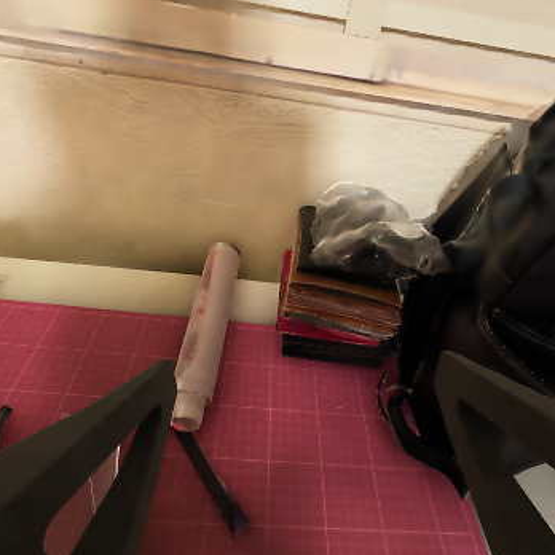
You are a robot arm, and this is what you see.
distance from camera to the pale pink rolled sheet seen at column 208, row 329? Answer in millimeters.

357

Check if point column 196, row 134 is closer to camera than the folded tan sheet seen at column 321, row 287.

nope

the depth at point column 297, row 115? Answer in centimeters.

37

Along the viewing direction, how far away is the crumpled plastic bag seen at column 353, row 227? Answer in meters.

0.33

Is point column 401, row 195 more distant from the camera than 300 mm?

yep

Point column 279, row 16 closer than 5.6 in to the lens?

nope

